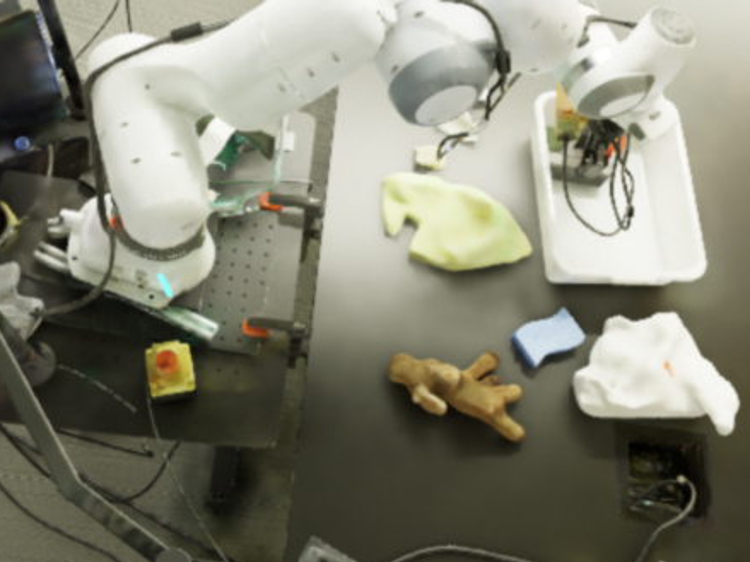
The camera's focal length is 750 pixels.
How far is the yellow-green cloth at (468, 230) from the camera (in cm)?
135.0
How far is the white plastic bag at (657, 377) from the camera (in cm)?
130.0
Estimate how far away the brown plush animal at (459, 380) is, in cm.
120.3
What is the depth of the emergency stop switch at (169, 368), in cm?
117.1
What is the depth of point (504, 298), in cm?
132.6
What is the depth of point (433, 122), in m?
0.813
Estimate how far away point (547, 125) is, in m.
1.428
